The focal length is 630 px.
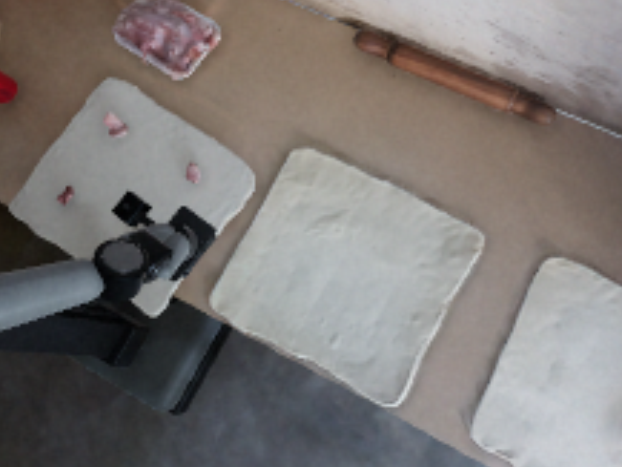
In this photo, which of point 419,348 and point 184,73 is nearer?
point 419,348

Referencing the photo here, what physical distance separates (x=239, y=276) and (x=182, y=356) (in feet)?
2.63

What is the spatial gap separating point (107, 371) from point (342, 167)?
3.712 ft

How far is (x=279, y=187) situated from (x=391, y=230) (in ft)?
0.76

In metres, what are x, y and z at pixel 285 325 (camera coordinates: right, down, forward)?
(-0.041, 0.164, 1.147)

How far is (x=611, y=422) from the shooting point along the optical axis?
0.96 m

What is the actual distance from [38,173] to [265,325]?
570 mm

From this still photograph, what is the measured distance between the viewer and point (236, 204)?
4.023ft

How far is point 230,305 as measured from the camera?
3.881 feet

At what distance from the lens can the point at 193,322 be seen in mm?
1920

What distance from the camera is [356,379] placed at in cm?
109.0

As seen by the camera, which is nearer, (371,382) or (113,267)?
(113,267)

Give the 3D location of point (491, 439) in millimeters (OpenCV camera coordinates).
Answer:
(299, 342, 1008)

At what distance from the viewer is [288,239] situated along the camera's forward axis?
46.56 inches

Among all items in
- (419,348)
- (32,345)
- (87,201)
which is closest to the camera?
(419,348)

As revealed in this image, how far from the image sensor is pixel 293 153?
122.0 cm

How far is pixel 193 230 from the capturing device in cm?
100.0
